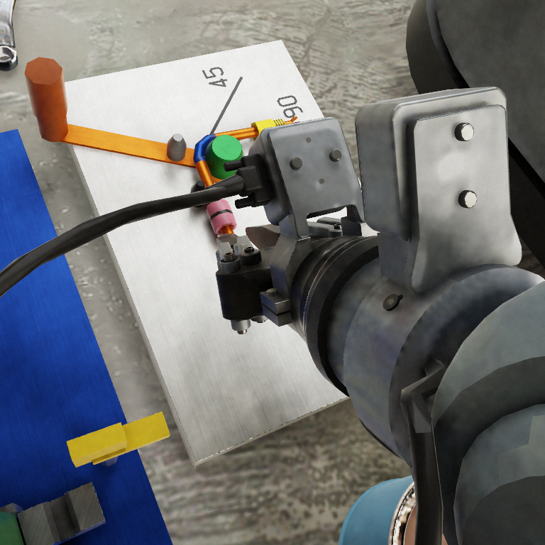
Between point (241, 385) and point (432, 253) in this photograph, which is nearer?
point (432, 253)

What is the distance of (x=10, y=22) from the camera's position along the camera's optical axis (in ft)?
1.63

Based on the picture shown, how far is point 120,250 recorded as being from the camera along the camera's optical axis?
16.82 inches

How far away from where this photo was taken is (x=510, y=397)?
0.445 feet

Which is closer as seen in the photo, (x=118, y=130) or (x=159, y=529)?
(x=159, y=529)

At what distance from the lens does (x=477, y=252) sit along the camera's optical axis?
0.638ft

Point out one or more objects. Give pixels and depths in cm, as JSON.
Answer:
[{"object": "pink grommet", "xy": [222, 208], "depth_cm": 43.9}]

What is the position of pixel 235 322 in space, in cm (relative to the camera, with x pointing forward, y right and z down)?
(31.3, -1.8, 2.5)

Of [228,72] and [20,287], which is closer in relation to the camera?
[20,287]

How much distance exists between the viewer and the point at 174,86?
49.5cm

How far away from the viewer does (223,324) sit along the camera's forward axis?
42.0 centimetres

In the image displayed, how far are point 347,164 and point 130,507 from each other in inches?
9.13

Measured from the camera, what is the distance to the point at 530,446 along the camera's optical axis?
0.12 meters

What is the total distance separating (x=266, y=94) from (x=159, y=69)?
8.8 cm

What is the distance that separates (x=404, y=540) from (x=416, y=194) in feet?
0.70

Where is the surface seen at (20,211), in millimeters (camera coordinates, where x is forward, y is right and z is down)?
(423, -171, -42)

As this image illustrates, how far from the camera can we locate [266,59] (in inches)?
20.75
